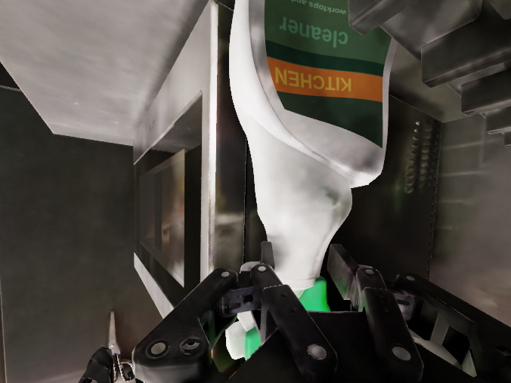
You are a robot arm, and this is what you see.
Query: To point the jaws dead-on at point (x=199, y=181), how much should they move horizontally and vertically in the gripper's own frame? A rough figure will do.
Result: To center point (x=199, y=181) on the tool axis, the gripper moves 8 cm to the left and 5 cm up.
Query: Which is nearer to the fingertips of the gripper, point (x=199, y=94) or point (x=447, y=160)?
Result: Of point (x=199, y=94) and point (x=447, y=160), the fingers are closer to point (x=199, y=94).
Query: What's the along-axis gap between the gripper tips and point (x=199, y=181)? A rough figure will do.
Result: Only counting the approach direction, point (x=199, y=181) is forward of the fingertip plane by 4 cm.
